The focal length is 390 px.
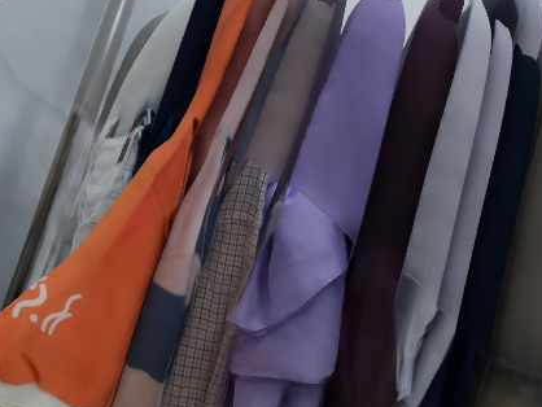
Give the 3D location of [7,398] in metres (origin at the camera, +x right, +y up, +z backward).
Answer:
(-0.215, -0.159, -0.336)

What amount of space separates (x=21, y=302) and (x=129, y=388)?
0.128 meters

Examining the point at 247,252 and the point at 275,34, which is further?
the point at 275,34

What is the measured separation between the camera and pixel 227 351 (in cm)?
36.7

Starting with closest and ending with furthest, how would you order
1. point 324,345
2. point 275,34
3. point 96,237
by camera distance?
1. point 324,345
2. point 96,237
3. point 275,34

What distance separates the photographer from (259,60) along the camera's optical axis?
1.300ft

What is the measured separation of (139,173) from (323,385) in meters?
0.255

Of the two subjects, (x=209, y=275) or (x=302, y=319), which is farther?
(x=209, y=275)

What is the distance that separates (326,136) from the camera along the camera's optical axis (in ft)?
1.176

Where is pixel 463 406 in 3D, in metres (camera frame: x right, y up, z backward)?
(0.172, -0.179, -0.346)

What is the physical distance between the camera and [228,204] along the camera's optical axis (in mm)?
375

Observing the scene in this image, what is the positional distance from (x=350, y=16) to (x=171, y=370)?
41.9cm

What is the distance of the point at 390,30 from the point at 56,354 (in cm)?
43.5

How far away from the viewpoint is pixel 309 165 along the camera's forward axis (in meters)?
0.356

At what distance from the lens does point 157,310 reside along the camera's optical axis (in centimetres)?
38.1

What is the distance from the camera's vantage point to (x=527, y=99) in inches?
15.01

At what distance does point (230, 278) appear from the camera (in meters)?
0.371
